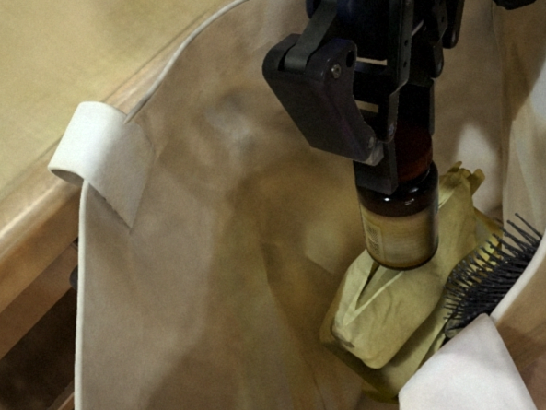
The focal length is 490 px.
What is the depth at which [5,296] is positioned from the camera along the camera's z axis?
0.234 meters

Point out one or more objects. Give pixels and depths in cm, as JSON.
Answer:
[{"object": "black hair brush", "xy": [508, 271], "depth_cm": 28.1}]

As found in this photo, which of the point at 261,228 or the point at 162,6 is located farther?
the point at 261,228

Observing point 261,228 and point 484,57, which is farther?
point 484,57

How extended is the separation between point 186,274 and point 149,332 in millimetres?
48

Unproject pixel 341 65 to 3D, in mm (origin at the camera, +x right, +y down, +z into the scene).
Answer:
(23, -48, 166)

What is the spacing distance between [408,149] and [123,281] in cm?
15.3

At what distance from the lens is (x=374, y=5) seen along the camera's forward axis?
0.176 meters

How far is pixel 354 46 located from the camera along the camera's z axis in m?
0.170

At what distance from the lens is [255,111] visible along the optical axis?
0.290m

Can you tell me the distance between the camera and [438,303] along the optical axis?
14.32 inches

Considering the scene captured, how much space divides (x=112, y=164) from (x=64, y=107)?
3.28 inches

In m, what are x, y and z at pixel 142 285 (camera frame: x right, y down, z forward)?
(-0.053, 0.032, 0.202)

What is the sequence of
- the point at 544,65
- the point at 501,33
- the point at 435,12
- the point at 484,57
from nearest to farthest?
the point at 435,12
the point at 544,65
the point at 501,33
the point at 484,57

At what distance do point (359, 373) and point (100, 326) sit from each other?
0.228 metres

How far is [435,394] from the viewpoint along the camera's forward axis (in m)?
0.113

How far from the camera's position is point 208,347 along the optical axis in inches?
8.89

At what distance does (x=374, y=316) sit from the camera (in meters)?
0.302
